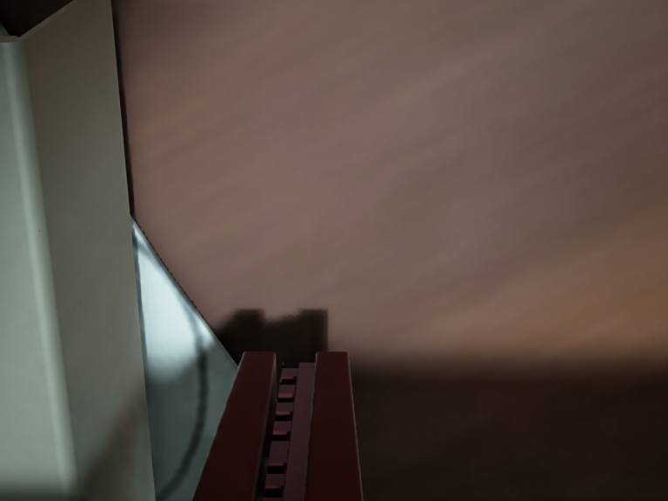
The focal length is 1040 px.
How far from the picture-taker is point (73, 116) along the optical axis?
10.5 cm

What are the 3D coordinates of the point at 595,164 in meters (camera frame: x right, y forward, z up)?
(0.035, 0.138, 0.011)

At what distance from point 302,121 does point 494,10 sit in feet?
0.09

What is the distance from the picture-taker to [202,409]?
152 millimetres

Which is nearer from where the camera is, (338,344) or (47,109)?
(47,109)

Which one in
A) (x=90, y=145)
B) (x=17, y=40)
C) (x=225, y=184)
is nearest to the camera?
(x=17, y=40)

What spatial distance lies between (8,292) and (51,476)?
2.1 cm

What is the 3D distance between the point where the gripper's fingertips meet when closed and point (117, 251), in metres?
0.03

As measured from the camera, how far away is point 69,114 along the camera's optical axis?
104 mm

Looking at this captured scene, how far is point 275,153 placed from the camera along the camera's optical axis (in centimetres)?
13.9

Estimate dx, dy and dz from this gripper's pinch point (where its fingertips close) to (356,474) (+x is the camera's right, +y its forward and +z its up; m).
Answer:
(0.007, -0.028, 0.001)

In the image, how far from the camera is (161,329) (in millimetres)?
147

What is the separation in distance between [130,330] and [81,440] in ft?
0.08

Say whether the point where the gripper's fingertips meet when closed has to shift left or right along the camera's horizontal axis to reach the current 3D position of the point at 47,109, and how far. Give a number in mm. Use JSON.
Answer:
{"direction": "left", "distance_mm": 22}

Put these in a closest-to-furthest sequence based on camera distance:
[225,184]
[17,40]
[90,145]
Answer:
1. [17,40]
2. [90,145]
3. [225,184]

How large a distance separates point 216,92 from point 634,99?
5.4 cm

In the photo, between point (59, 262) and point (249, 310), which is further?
point (249, 310)

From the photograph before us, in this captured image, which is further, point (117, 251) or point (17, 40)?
point (117, 251)

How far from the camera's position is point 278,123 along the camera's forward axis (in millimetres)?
137

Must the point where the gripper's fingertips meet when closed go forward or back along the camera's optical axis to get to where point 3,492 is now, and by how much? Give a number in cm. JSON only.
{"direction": "back", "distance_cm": 2.4}

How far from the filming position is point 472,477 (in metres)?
0.16

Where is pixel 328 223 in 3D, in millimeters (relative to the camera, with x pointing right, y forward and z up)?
(-1, 143, 4)

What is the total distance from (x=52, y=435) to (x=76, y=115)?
0.105 feet

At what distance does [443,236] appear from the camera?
0.468 feet

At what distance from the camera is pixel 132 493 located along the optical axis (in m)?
0.13

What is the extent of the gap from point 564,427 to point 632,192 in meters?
0.04

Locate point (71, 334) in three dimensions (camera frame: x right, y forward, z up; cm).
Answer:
(-2.6, 10.5, -0.8)
